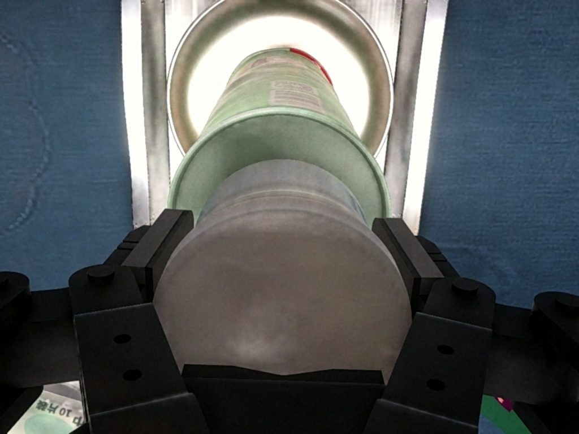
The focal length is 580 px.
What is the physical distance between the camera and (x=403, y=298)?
0.115 m

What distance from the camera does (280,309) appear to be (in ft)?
0.378

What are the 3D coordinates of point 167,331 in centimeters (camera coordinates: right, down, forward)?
(-2.5, 2.3, 11.7)

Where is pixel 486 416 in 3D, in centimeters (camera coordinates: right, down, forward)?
(12.4, 12.5, 36.4)

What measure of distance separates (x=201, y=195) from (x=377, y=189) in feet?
0.179

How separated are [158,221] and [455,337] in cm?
8.0

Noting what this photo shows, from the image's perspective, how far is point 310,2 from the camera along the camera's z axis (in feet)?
1.115

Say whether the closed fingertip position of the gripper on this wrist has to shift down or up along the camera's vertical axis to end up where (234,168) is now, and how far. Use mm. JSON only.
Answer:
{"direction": "up", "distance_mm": 24}

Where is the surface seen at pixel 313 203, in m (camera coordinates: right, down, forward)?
(0.005, -0.003, 0.115)

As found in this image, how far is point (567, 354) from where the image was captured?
10.0 cm

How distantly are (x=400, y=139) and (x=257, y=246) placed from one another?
10.88 inches

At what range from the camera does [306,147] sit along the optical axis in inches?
6.84

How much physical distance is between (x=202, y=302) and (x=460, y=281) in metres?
0.051

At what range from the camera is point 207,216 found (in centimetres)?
12.4

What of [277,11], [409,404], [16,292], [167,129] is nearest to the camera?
[409,404]

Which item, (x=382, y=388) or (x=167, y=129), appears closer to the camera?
(x=382, y=388)

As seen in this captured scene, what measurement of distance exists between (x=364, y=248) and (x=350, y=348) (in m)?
0.023

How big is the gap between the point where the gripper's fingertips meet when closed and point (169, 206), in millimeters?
43

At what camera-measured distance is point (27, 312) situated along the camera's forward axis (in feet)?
0.355

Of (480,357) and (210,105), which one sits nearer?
(480,357)

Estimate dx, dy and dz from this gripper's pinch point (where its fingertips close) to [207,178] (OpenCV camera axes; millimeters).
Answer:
(-23, -21, 22)

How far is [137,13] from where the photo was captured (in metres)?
0.334

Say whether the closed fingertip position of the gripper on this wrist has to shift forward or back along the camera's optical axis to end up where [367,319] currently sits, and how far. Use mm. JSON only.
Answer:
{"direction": "back", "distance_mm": 39}

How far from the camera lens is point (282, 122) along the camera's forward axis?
0.560 feet

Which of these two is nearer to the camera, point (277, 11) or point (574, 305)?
point (574, 305)

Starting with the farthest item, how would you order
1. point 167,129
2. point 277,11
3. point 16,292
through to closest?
1. point 167,129
2. point 277,11
3. point 16,292
